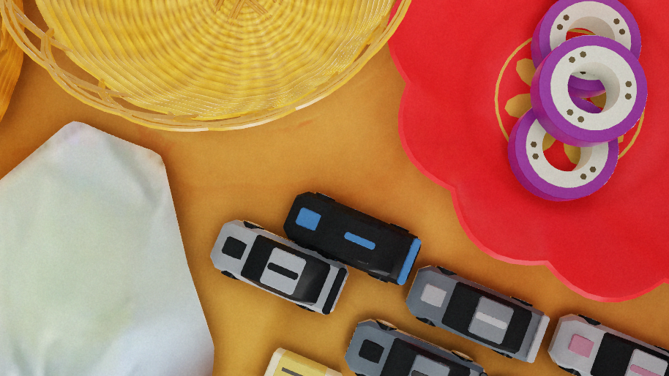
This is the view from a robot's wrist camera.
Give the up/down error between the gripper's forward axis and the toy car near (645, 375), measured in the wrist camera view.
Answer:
down by 7.2 cm
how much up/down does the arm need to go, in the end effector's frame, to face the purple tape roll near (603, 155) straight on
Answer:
up by 1.8 cm
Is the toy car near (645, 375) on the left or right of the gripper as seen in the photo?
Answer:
right
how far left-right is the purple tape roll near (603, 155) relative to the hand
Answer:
right by 11.4 cm
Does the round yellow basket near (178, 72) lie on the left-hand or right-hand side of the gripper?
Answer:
left
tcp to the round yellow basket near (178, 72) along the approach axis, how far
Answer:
15.7 cm
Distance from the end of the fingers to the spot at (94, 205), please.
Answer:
15.7 cm
